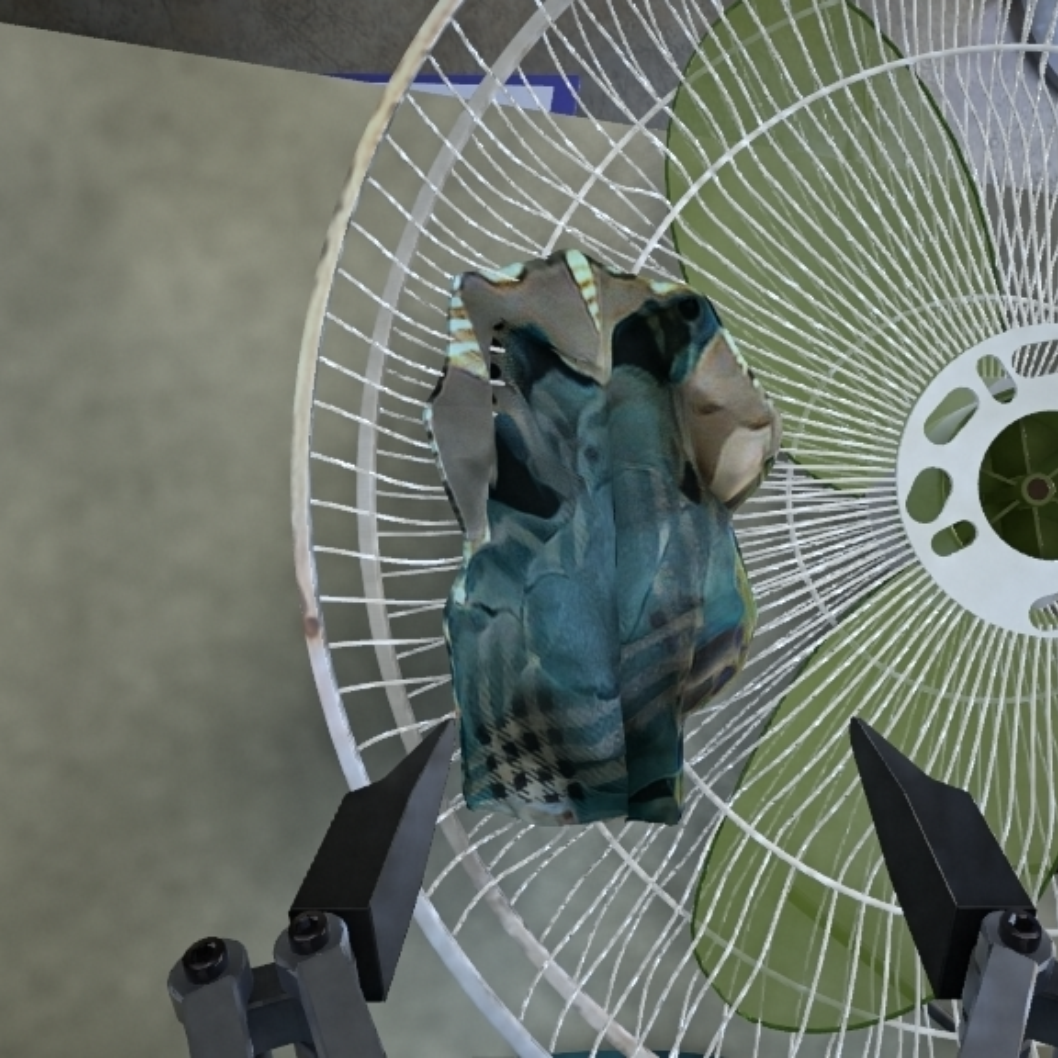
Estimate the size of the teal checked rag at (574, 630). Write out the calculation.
Real size: about 16.6 cm
Edges: (548, 826), (622, 272)
Size in the image = sqrt((622 - 548)^2 + (826 - 272)^2) = 559 px
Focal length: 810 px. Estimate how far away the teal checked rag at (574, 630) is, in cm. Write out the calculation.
Distance from the camera = focal length * real size / size in the image = 810 * 16.6 / 559 = 24.1 cm
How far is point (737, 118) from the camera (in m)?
0.259
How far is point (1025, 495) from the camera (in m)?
0.255
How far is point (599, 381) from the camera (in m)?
0.246
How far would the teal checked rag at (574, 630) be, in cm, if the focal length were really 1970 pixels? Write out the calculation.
Distance from the camera = focal length * real size / size in the image = 1970 * 16.6 / 559 = 58.5 cm
